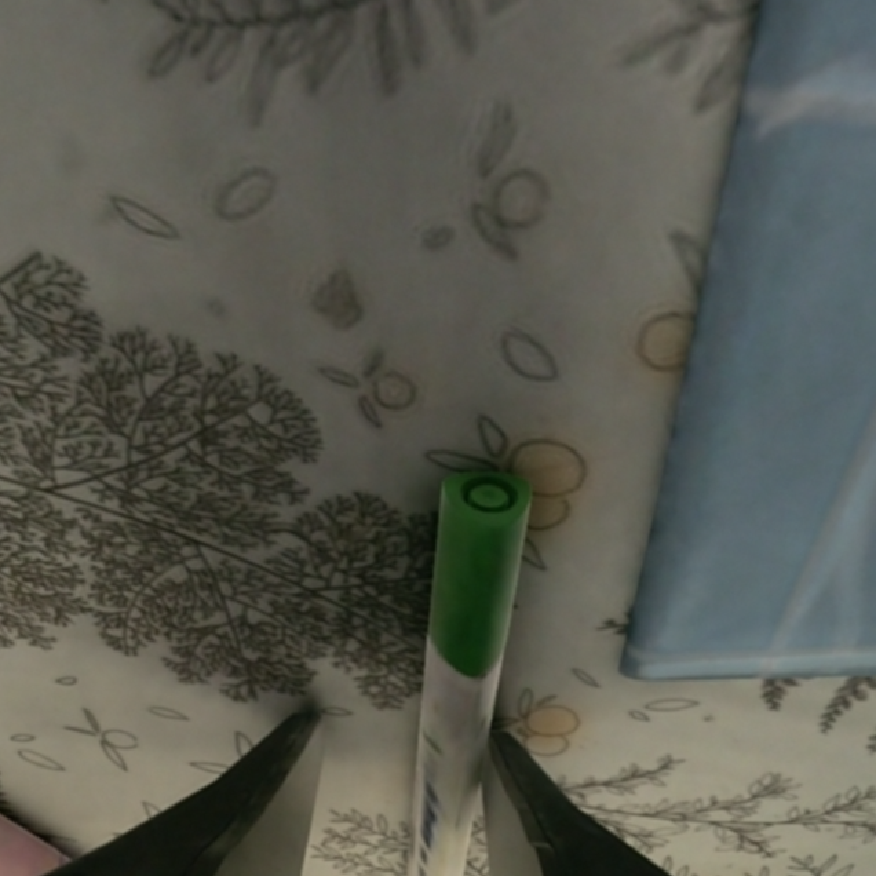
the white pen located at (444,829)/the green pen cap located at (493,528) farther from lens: the white pen
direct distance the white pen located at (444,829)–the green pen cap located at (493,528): 0.077 m
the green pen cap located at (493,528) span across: 0.012 m
